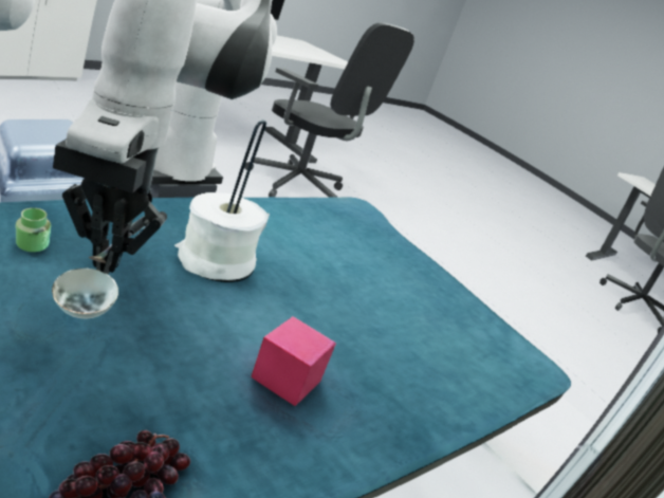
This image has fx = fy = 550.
From the camera, how far is point (503, 331)?
Somewhere near 1.04 m.
Checking: how far is the ladle near (96, 292) from my camera right now?
That's 0.58 m.
Out of the pink block near (303, 347) and the paper towel roll near (207, 236), which is closer in?
Looks like the pink block.
Looking at this photo, what's the depth of point (247, 233)?
Estimated at 0.86 m.
